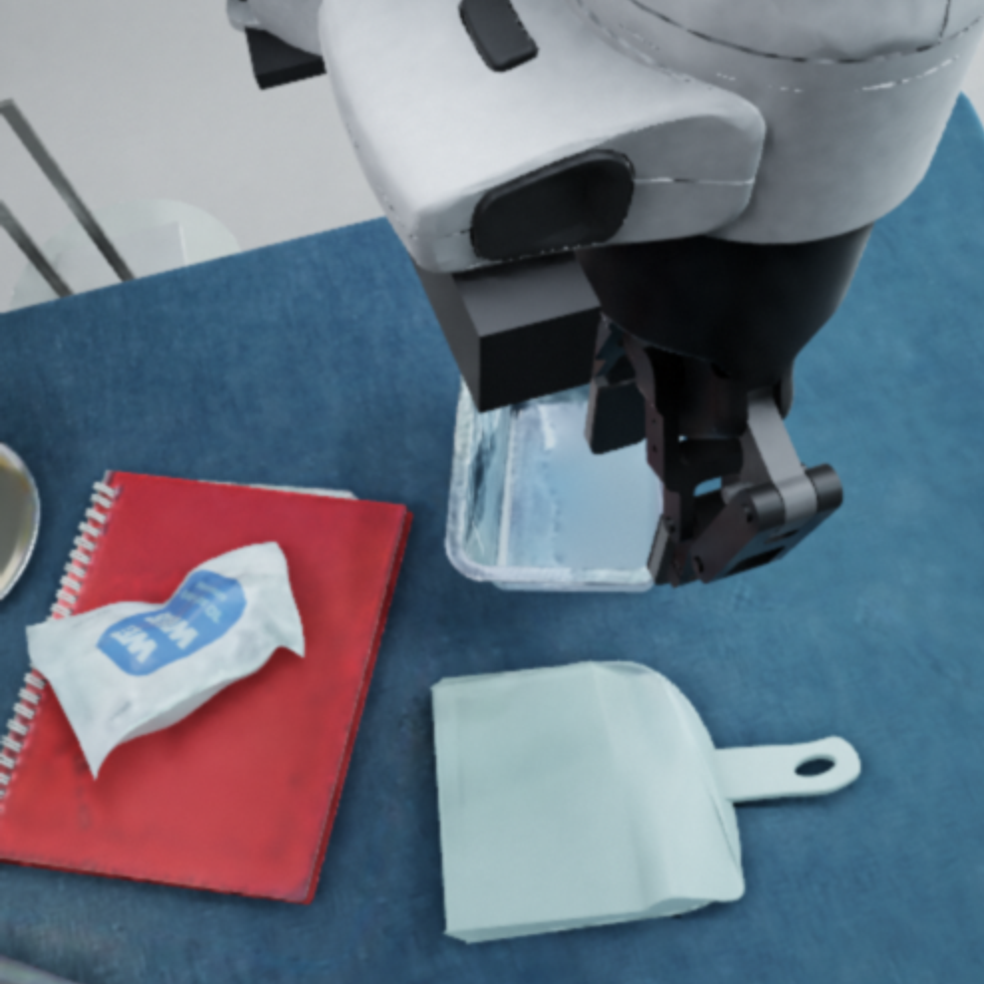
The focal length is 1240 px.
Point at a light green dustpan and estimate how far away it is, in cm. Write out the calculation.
Pixel: (588, 741)
Endpoints: (440, 812), (860, 763)
Size in the image = √((860 − 440)² + (812 − 763)²) = 423 px
Real size ≈ 20.2 cm
Depth = focal length × real size ÷ size in the image = 1240 × 20.2 ÷ 423 = 59.2 cm
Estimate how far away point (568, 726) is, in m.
0.60
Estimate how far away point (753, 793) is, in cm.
59.2
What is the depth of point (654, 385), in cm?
32.5
